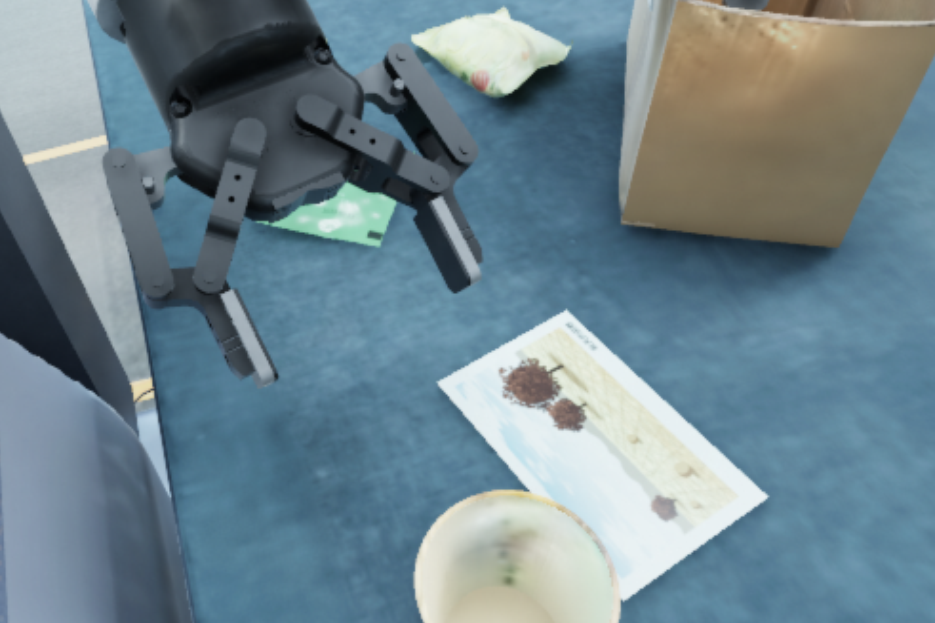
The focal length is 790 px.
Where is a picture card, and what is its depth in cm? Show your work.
Pixel: (562, 420)
Edges: (516, 339), (694, 548)
Apparent size = sqrt((694 - 516)**2 + (548 - 339)**2) = 275 px
True size ~ 14.0 cm
Depth = focal length * true size / apparent size = 790 * 14.0 / 275 = 40.2 cm
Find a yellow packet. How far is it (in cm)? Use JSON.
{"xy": [496, 65], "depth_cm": 59.7}
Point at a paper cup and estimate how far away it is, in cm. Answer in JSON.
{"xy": [494, 557], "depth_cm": 34.0}
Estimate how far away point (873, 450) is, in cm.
39.3
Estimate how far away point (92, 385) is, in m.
0.763
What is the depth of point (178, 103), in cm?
30.7
